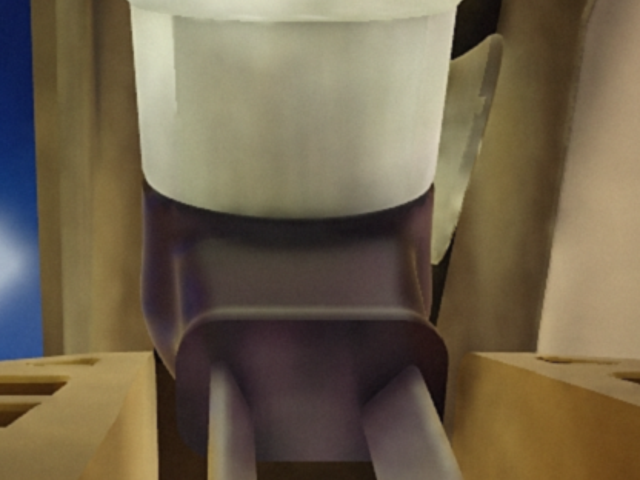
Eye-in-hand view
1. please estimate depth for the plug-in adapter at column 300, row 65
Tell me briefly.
0.088 m, roughly.
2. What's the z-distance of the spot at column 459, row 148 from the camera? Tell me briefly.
About 0.180 m.
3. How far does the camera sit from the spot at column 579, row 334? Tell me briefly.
Looks like 0.128 m.
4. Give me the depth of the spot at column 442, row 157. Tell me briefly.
It's roughly 0.183 m from the lens.
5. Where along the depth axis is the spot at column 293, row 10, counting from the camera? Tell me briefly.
I'd estimate 0.085 m.
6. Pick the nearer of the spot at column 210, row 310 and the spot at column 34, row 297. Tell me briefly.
It's the spot at column 210, row 310.
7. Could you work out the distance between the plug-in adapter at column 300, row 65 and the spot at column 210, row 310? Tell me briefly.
It comes to 0.025 m.
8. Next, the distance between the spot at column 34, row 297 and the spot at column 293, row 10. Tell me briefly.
My estimate is 0.185 m.
